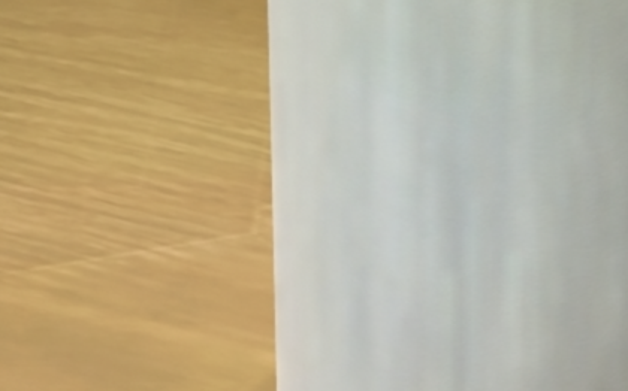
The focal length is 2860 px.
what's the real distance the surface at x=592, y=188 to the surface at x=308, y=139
approx. 48 millimetres

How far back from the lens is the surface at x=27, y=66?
approx. 719 millimetres

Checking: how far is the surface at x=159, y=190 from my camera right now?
approx. 675 millimetres

